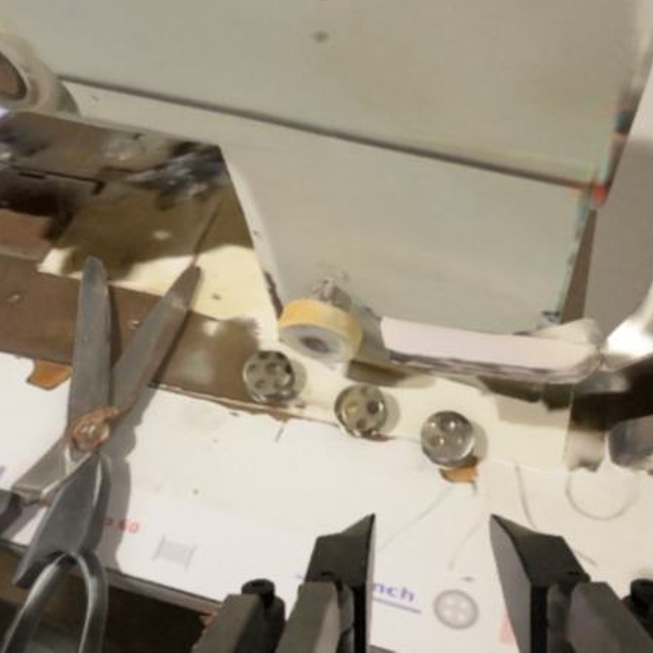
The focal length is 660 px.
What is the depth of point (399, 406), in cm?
31.6
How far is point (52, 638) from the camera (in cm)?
74.2
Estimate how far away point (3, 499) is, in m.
0.29
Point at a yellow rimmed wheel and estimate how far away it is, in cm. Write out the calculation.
Position in the image: (295, 327)
Opposite edges: (279, 318), (359, 344)
Size in pixels = √((359 - 279)² + (344 - 318)²) = 84 px
Actual size ≈ 3.6 cm
Distance from the camera = focal length · actual size / size in pixels = 660 · 3.6 / 84 = 28.3 cm
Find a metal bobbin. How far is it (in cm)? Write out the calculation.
Position in the image: (446, 431)
Opposite edges: (447, 410), (447, 469)
Size in pixels = 469 - 410 = 59 px
Actual size ≈ 2.6 cm
Distance from the camera = focal length · actual size / size in pixels = 660 · 2.6 / 59 = 29.1 cm
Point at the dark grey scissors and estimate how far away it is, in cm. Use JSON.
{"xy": [98, 407], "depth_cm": 31.4}
